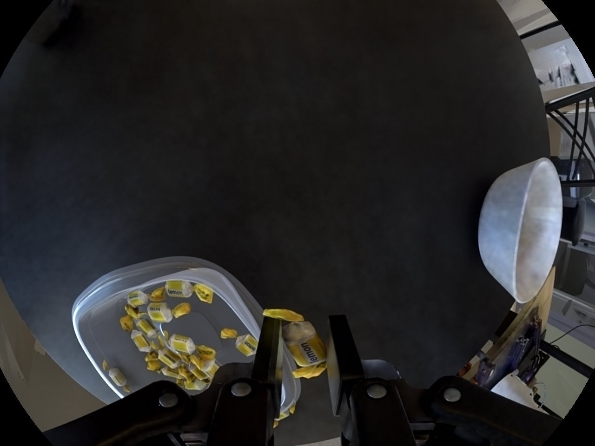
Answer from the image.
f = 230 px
From this vantage point, how far off is the white bowl at column 518, row 252? [cm] Tell me briefly.
=> The camera is 20.7 centimeters from the white bowl at column 518, row 252.
What distance is the sweet at column 313, row 361 from the camera at? [cm] Tell me briefly.
=> I'd say 8.1 centimeters.
What is the true 3D distance from the sweet at column 313, row 361 to the white bowl at column 518, row 252? [cm] Tell me briefly.
=> roughly 32.4 centimeters
Find the depth of point column 295, row 433. [cm] Tell me briefly.
=> 22.5 centimeters or so.
Where along the depth axis is point column 371, row 126, counting from the camera? [cm] Tell me briefly.
=> Its depth is about 17.5 centimeters.
